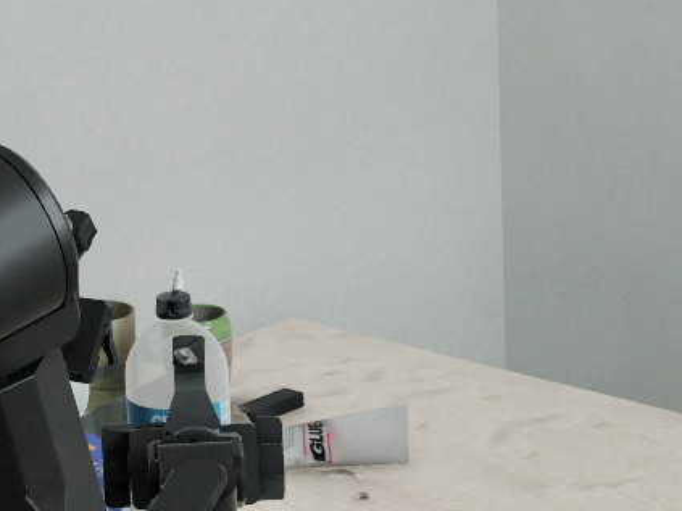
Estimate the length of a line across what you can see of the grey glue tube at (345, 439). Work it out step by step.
Actual span ≈ 4.8 cm
Opposite edges: (344, 414), (347, 465)
Span in pixels = √((347 − 344)² + (465 − 414)²) = 51 px
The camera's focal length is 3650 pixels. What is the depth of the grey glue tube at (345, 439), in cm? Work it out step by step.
Distance from the camera = focal length × actual span ÷ span in pixels = 3650 × 4.8 ÷ 51 = 343.5 cm
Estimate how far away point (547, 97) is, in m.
3.847
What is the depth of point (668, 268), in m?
3.785
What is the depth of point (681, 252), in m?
3.768
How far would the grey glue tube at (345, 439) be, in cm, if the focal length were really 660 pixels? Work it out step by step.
Distance from the camera = focal length × actual span ÷ span in pixels = 660 × 4.8 ÷ 51 = 62.1 cm
